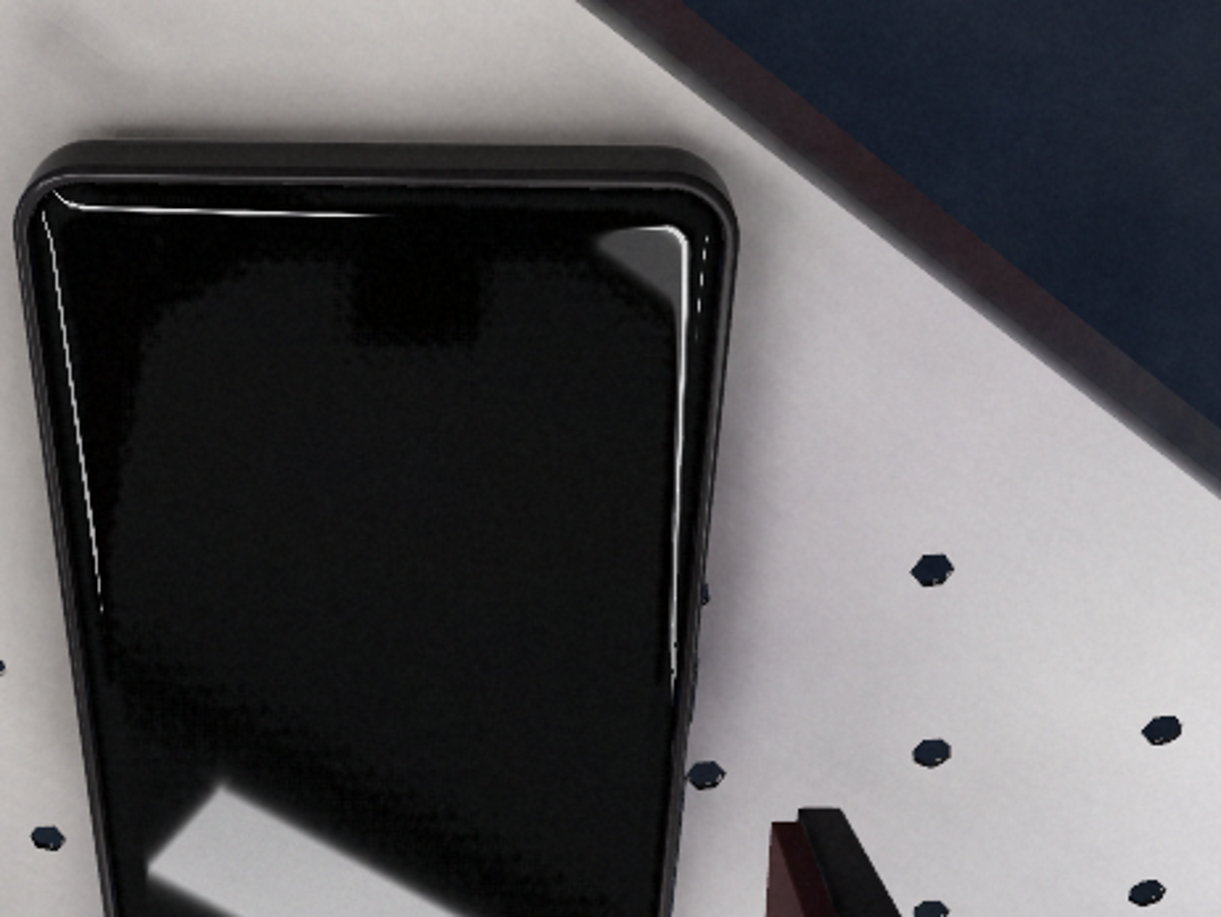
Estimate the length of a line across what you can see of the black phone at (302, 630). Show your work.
Actual span ~ 7.1 cm
Endpoints: (66, 630), (700, 630)
Apparent span = 700 - 66 = 634 px
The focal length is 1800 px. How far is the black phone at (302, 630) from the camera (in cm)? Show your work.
Distance = focal length * actual span / apparent span = 1800 * 7.1 / 634 = 20.2 cm
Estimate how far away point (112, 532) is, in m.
0.194
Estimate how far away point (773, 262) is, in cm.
18.8
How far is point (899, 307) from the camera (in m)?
0.191
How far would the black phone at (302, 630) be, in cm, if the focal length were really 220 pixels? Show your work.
Distance = focal length * actual span / apparent span = 220 * 7.1 / 634 = 2.5 cm
